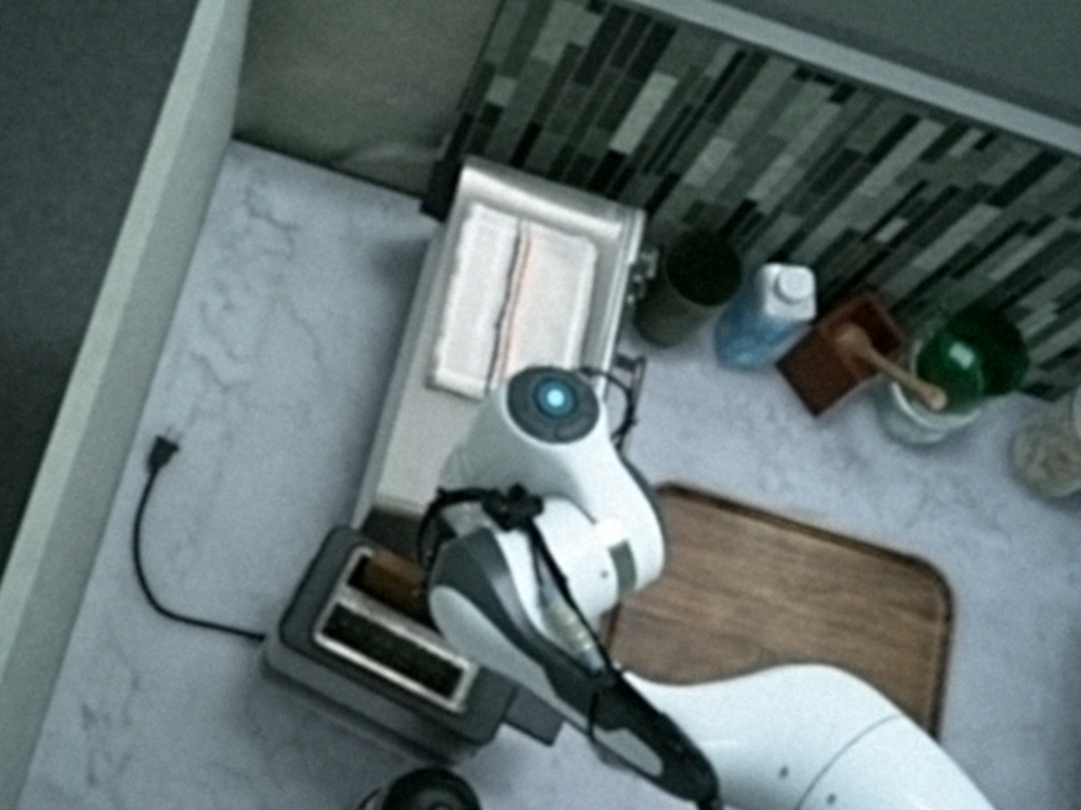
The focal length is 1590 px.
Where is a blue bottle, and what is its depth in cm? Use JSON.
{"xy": [738, 330], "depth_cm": 178.2}
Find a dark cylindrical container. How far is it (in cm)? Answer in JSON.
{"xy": [661, 321], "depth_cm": 177.1}
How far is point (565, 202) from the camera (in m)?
1.623
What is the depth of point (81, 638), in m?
1.598
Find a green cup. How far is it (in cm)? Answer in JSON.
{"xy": [975, 367], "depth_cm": 179.9}
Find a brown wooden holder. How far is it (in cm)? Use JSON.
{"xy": [809, 374], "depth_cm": 180.9}
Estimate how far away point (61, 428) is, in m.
1.180
